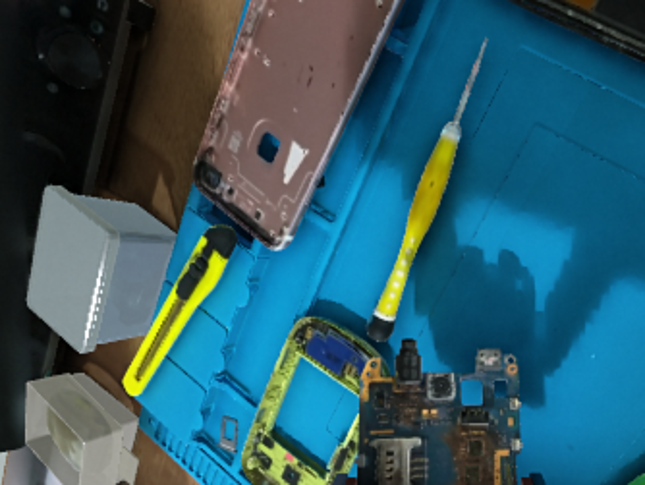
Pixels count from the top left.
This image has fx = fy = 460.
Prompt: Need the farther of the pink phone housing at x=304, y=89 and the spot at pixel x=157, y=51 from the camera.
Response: The spot at pixel x=157, y=51.

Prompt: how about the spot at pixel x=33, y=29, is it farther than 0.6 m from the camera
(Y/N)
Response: N

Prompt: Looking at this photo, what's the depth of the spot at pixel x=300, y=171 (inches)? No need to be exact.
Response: 9 in from the camera.

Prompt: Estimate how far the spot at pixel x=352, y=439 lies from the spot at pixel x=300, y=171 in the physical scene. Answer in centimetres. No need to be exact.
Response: roughly 13 cm

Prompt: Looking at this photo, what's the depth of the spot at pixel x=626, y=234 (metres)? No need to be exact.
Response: 0.15 m.

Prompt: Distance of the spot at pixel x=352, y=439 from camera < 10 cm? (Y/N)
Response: N

